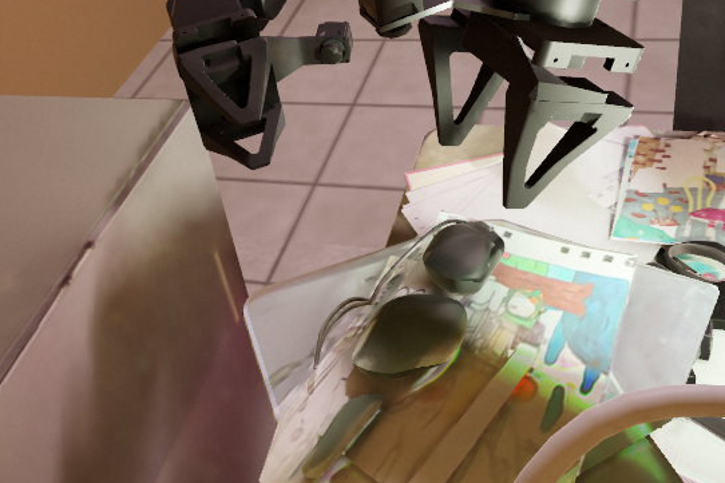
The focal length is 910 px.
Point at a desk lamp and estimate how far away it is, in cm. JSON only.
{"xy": [709, 400], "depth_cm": 24.8}
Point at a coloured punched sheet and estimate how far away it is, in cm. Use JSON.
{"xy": [511, 373], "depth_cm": 50.0}
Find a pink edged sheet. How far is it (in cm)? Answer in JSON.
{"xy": [463, 167], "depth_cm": 84.5}
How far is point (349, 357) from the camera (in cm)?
53.9
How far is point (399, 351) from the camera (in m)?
0.507
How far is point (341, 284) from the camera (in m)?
0.599
